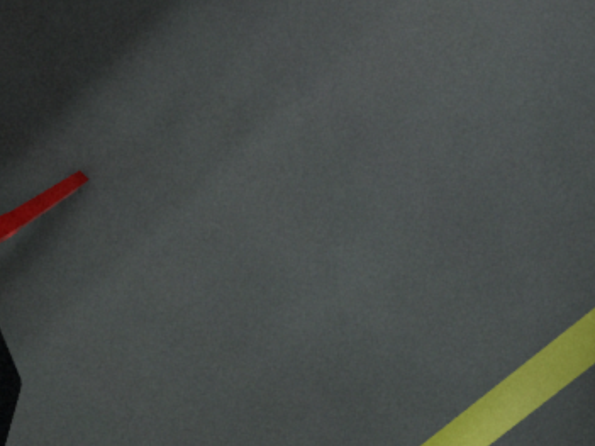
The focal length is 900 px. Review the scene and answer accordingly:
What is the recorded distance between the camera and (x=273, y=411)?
0.916 meters

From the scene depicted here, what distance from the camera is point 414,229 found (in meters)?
0.850

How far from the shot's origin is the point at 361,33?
791 mm

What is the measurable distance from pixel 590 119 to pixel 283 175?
28.6 centimetres

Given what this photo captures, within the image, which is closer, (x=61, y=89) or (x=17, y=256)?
(x=61, y=89)

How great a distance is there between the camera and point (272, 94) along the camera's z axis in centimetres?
81.1

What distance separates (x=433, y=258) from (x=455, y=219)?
4.4cm

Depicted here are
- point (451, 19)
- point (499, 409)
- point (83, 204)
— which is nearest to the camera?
point (451, 19)

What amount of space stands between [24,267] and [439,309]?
0.402m

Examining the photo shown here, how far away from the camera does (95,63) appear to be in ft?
2.647

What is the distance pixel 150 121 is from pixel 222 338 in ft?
0.740

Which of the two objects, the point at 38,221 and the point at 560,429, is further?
the point at 560,429

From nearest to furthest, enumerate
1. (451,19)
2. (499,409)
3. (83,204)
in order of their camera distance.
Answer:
(451,19), (83,204), (499,409)

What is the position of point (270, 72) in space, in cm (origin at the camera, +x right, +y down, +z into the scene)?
(-2.4, -13.6, 80.5)

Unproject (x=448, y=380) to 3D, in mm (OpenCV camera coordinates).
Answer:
(150, 157, 900)

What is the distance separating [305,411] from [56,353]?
254 millimetres

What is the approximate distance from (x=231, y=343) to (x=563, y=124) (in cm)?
38.0

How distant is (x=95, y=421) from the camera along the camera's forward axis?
92.5 centimetres

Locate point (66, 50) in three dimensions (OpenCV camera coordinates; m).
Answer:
(-0.206, -0.155, 0.803)

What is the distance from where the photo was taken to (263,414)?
3.011 feet

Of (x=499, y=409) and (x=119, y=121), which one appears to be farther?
(x=499, y=409)

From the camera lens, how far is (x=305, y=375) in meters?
0.903

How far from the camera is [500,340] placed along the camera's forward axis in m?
0.885
